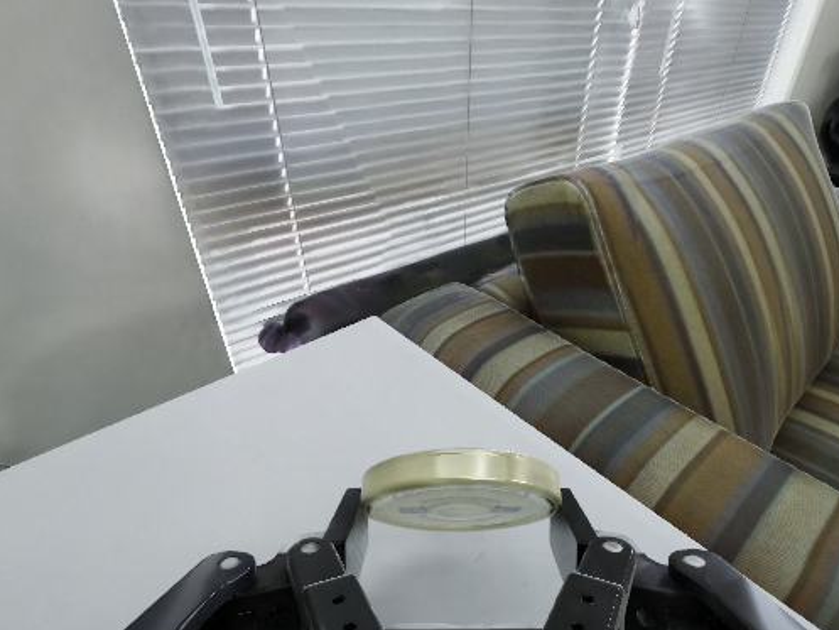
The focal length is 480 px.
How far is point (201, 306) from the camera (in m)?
0.665
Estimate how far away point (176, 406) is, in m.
0.273
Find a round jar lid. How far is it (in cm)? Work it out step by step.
Pixel: (416, 495)
Edges: (361, 489), (560, 489)
Apparent size = 560 - 361 = 199 px
Actual size ~ 6.1 cm
Distance from the camera = focal length * actual size / apparent size = 480 * 6.1 / 199 = 14.7 cm
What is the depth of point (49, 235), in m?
0.522
